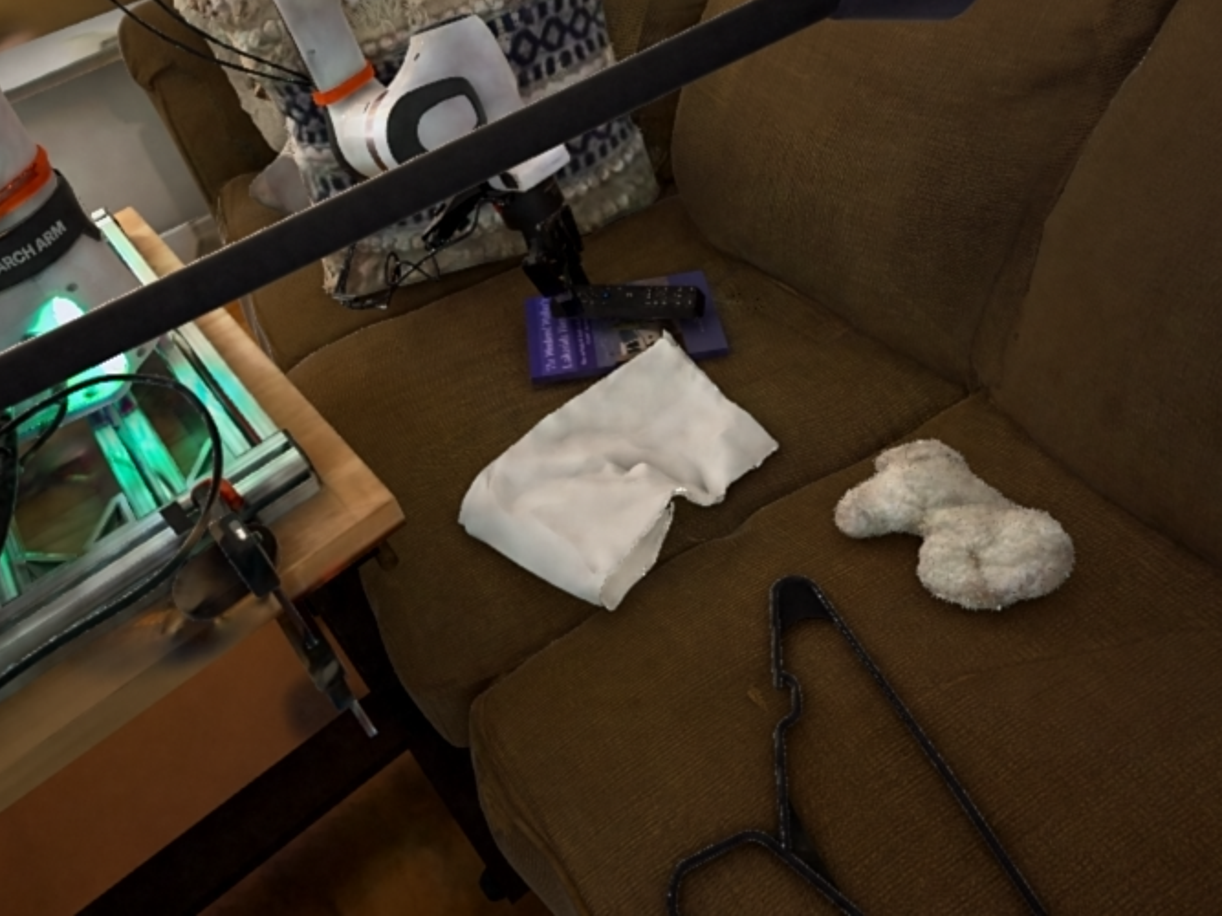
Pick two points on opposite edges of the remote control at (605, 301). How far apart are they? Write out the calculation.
Real span ≈ 18.3 cm
Edge pixels: (549, 301), (705, 301)
Apparent span = 705 − 549 = 156 px
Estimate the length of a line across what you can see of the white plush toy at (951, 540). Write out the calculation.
Real span ≈ 9.9 cm
Edge pixels: (922, 584), (989, 487)
Apparent span = √((989 − 922)² + (584 − 487)²) = 118 px
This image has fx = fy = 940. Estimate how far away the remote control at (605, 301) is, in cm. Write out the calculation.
Distance from the camera = focal length × real span ÷ apparent span = 940 × 18.3 ÷ 156 = 110.3 cm
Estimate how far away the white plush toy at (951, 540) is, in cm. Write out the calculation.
Distance from the camera = focal length × real span ÷ apparent span = 940 × 9.9 ÷ 118 = 78.9 cm
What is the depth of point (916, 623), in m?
0.782
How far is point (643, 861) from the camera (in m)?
0.688
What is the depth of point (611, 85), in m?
0.244
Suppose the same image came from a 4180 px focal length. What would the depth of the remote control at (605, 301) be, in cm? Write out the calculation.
Distance from the camera = focal length × real span ÷ apparent span = 4180 × 18.3 ÷ 156 = 490.3 cm
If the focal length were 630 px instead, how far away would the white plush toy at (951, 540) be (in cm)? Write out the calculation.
Distance from the camera = focal length × real span ÷ apparent span = 630 × 9.9 ÷ 118 = 52.9 cm
